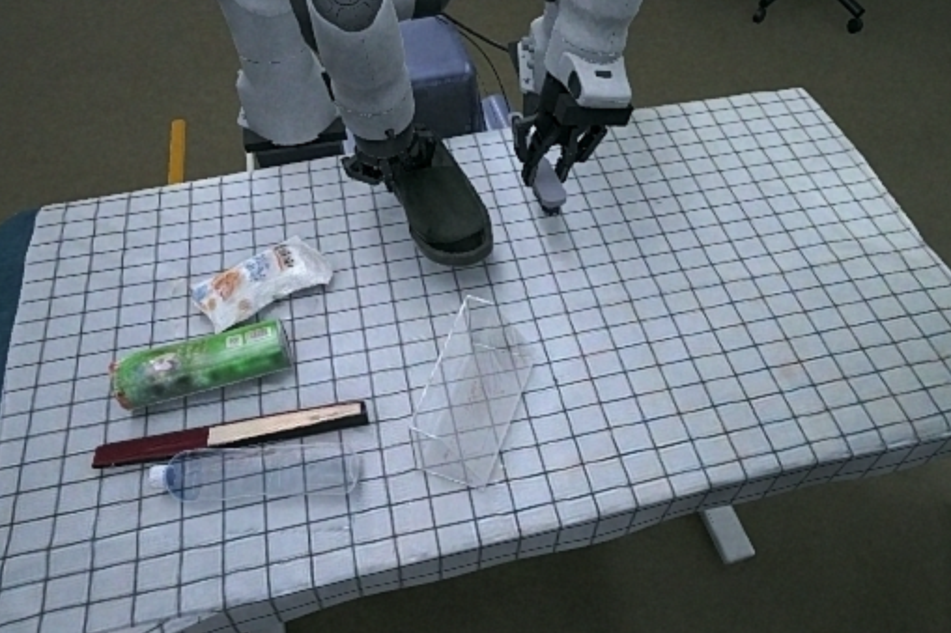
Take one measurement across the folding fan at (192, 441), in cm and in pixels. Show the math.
True size ≈ 33.1 cm
Edges: (93, 459), (367, 410)
Size in pixels = √((367 − 93)² + (459 − 410)²) = 278 px
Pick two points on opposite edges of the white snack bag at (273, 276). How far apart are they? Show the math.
True size ≈ 17.9 cm
Edges: (201, 309), (321, 255)
Size in pixels = √((321 − 201)² + (309 − 255)²) = 132 px
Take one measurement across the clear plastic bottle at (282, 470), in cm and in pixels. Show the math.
True size ≈ 21.5 cm
Edges: (162, 477), (356, 467)
Size in pixels = √((356 − 162)² + (477 − 467)²) = 194 px
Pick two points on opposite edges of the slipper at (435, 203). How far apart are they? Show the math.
True size ≈ 15.6 cm
Edges: (413, 169), (475, 263)
Size in pixels = √((475 − 413)² + (263 − 169)²) = 113 px
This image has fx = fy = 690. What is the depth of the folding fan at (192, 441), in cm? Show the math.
Depth = focal length × true size ÷ size in pixels = 690 × 33.1 ÷ 278 = 82.2 cm
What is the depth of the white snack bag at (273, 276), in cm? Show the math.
Depth = focal length × true size ÷ size in pixels = 690 × 17.9 ÷ 132 = 93.6 cm
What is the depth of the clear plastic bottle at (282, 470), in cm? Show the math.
Depth = focal length × true size ÷ size in pixels = 690 × 21.5 ÷ 194 = 76.5 cm
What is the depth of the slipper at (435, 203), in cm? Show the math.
Depth = focal length × true size ÷ size in pixels = 690 × 15.6 ÷ 113 = 95.3 cm
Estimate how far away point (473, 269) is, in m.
1.023
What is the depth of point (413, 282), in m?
1.008
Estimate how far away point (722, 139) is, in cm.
120.0
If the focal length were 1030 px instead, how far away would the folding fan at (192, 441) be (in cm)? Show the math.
Depth = focal length × true size ÷ size in pixels = 1030 × 33.1 ÷ 278 = 122.6 cm
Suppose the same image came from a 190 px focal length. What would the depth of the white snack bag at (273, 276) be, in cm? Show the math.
Depth = focal length × true size ÷ size in pixels = 190 × 17.9 ÷ 132 = 25.8 cm
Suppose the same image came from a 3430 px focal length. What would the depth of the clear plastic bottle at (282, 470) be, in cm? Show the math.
Depth = focal length × true size ÷ size in pixels = 3430 × 21.5 ÷ 194 = 380.1 cm
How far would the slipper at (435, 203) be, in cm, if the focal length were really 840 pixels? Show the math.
Depth = focal length × true size ÷ size in pixels = 840 × 15.6 ÷ 113 = 116.0 cm
